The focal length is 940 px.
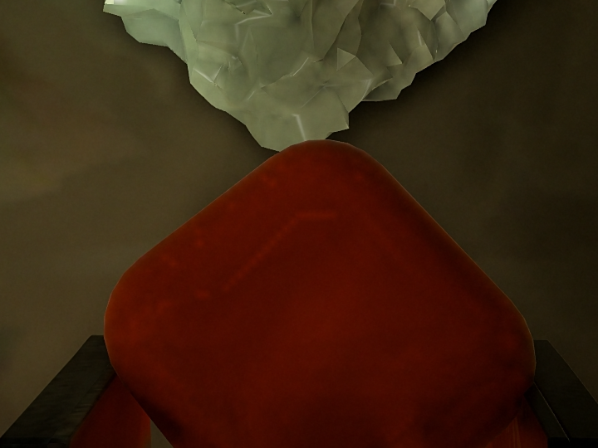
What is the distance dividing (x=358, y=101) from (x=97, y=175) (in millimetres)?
51

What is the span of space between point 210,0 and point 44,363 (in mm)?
69

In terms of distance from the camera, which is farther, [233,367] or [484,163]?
[484,163]

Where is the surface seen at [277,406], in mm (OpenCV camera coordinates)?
(-2, 18, 93)

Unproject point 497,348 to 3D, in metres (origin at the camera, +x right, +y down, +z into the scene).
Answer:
(0.020, 0.013, 0.096)

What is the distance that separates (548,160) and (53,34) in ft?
0.327

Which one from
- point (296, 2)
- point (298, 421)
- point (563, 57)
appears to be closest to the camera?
point (298, 421)

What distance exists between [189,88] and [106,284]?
0.137 feet

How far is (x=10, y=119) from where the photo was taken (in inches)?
7.11

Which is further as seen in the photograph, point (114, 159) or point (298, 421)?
point (114, 159)

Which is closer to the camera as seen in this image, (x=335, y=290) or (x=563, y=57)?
(x=335, y=290)

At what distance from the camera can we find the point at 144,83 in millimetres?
183

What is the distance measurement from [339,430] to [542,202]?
0.095 meters

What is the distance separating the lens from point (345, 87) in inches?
6.59

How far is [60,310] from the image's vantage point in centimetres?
16.8

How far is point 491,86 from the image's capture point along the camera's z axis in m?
0.182

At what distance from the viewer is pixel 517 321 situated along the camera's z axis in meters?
0.099

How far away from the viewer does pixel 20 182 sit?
176 millimetres

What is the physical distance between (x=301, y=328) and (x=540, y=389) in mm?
27

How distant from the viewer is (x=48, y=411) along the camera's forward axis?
0.308 feet

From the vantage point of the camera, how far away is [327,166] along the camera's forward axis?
4.04 inches

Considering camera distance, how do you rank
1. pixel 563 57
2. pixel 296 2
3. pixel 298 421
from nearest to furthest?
pixel 298 421
pixel 296 2
pixel 563 57

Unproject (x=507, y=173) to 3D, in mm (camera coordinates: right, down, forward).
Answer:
(39, -9, 176)
